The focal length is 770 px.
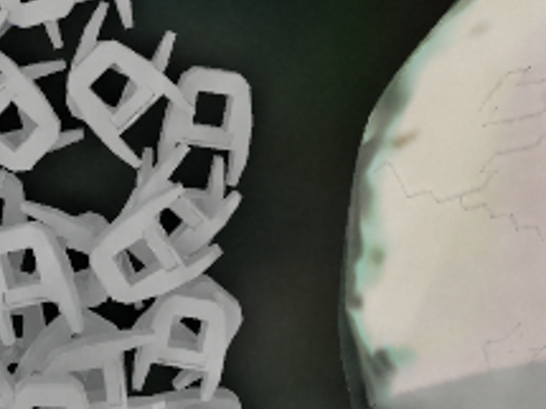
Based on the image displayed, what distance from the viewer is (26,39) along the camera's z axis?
0.191m

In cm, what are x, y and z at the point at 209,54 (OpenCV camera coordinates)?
(-1.7, -4.0, 20.4)

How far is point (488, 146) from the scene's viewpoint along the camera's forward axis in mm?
152

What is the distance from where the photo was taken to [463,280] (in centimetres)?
16.2

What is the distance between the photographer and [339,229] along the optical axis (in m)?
0.226

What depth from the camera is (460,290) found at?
16.3cm

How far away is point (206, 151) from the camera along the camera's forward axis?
21.1 centimetres

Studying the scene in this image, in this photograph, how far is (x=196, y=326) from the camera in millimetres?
223

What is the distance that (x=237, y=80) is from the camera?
200 millimetres

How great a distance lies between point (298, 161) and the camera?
0.714 feet
